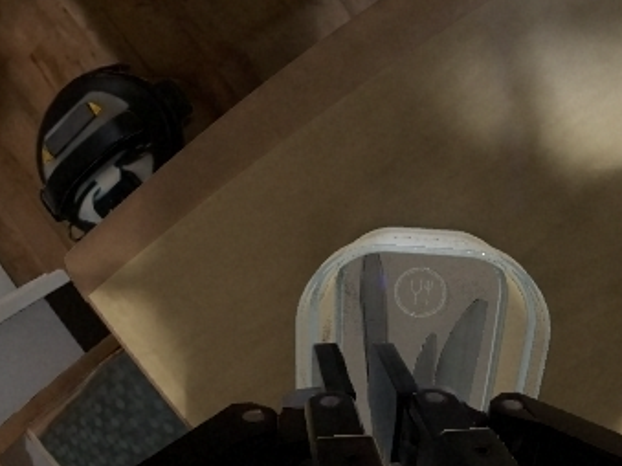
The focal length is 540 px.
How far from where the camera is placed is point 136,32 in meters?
0.977

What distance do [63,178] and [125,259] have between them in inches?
24.25

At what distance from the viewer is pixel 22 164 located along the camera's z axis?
3.583ft

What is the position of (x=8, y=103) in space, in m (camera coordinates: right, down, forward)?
(-0.672, -0.315, 1.063)

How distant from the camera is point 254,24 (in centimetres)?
93.8

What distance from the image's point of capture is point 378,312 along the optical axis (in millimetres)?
206

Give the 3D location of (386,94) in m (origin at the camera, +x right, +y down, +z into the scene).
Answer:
(0.029, -0.053, 0.199)

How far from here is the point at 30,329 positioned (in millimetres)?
962

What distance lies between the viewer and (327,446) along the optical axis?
9.3 centimetres

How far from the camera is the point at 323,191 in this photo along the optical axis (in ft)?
0.696

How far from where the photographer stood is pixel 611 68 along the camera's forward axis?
0.179 metres

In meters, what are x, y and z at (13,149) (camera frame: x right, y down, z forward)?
(-0.668, -0.210, 1.088)

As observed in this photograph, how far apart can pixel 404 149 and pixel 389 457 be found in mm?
116

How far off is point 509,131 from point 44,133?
813 millimetres

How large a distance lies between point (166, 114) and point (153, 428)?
0.451 meters

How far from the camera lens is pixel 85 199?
80.9cm

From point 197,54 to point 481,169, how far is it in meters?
0.877
